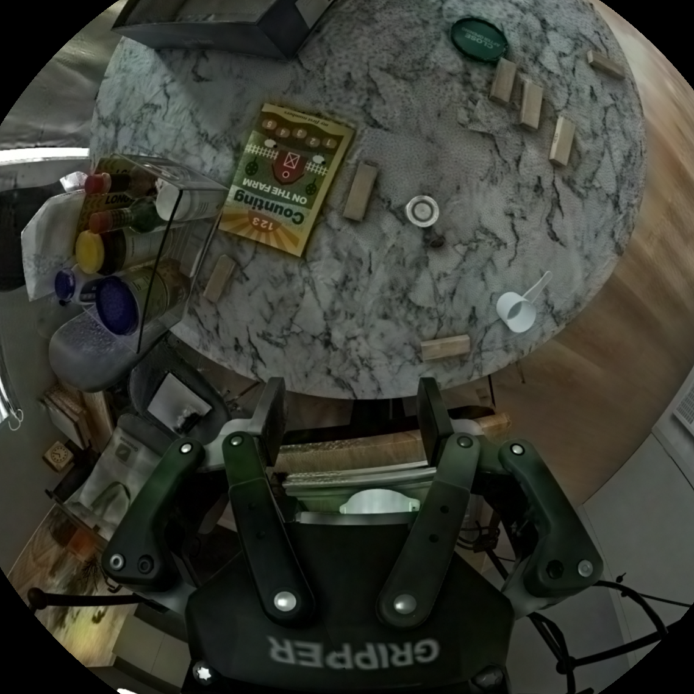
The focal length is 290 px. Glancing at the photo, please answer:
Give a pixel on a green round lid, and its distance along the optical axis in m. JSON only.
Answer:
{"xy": [484, 43], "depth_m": 0.209}

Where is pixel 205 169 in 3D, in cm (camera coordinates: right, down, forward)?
(-21.6, -26.5, 34.6)

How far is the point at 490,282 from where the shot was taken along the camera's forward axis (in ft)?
1.235

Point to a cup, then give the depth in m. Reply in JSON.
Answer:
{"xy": [521, 312], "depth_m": 0.382}

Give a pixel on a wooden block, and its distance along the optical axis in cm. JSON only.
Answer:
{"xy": [226, 268], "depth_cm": 39.9}

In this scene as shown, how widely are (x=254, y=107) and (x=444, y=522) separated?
478mm

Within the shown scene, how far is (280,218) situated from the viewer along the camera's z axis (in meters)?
0.364

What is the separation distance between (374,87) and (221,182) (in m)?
0.253

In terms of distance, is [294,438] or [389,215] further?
[294,438]

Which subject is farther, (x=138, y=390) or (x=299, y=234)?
(x=138, y=390)

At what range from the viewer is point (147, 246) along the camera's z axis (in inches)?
12.97

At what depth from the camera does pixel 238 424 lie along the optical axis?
4.15 inches

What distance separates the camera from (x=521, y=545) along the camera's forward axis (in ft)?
0.222

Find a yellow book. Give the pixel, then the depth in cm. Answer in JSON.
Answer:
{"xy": [294, 152], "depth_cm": 32.0}

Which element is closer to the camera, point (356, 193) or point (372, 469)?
point (356, 193)

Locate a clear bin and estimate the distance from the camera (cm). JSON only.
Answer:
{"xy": [172, 257], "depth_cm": 31.9}

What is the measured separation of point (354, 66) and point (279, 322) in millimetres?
400

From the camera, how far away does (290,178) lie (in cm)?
33.8

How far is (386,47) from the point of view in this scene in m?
0.241

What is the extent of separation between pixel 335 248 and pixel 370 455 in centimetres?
42.5

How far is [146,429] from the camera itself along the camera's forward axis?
43.22 inches

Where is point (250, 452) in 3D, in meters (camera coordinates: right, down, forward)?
(-0.032, 0.034, 0.087)
